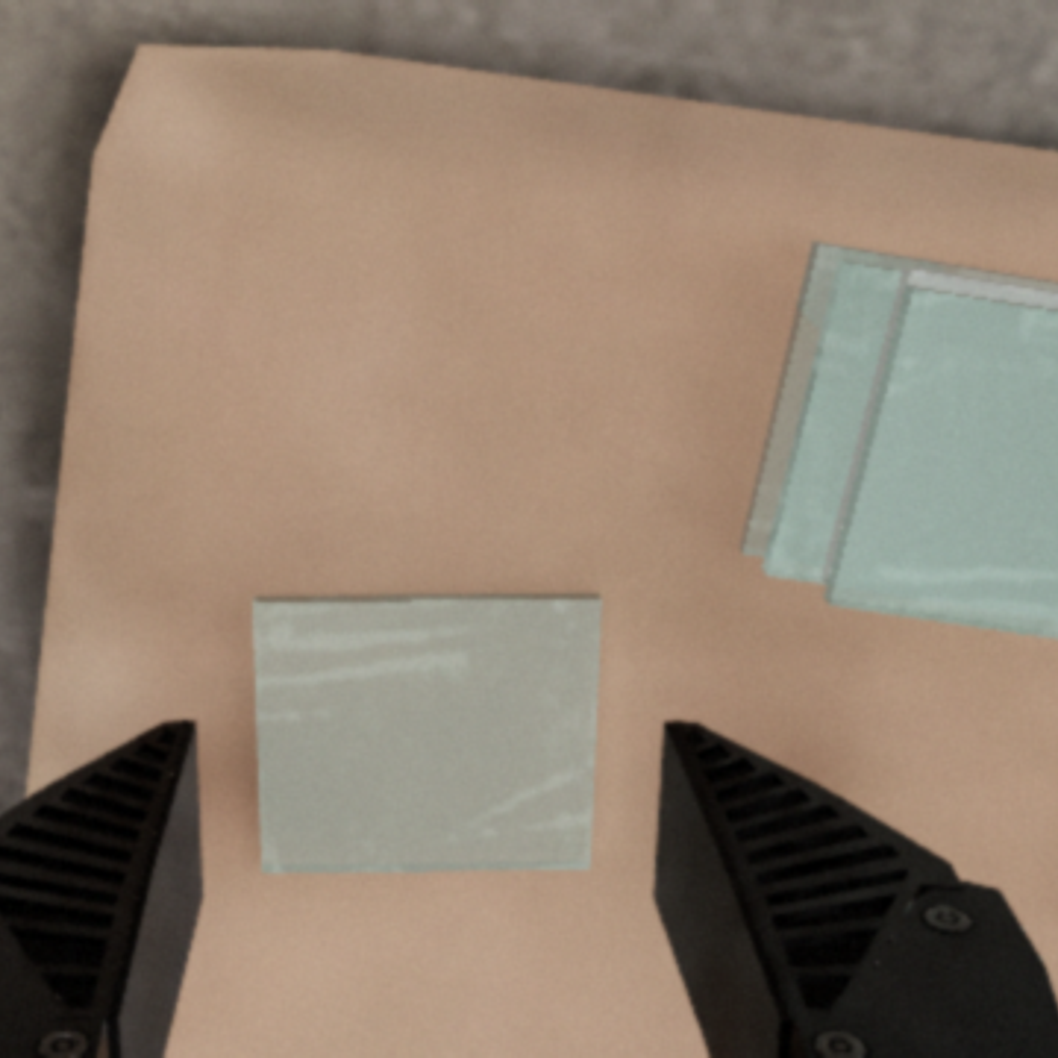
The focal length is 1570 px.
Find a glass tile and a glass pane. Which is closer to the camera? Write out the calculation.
Glass tile: pixel (371, 789), depth ~ 23.5 cm
Glass pane: pixel (1035, 448), depth ~ 20.9 cm
Comparison: 20.9 < 23.5
Closer to the camera: glass pane
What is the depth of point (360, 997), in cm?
24.9
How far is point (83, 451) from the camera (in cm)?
22.0
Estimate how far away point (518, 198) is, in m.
0.210
